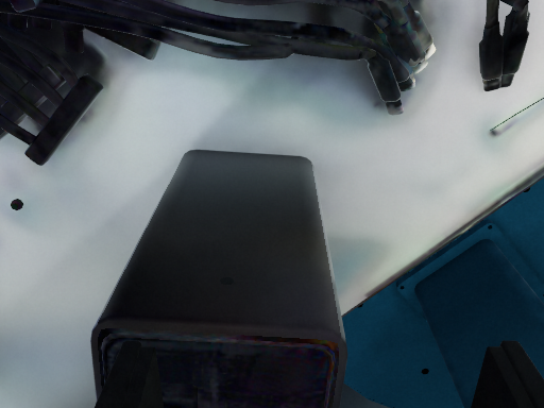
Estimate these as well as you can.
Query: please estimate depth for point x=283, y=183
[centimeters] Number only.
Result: 23.0
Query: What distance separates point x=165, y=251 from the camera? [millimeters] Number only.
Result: 170
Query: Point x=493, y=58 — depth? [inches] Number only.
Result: 9.3
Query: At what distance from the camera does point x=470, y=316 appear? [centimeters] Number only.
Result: 69.1
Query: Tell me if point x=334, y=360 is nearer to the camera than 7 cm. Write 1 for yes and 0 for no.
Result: 0
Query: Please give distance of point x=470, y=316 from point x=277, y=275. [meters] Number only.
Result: 0.605
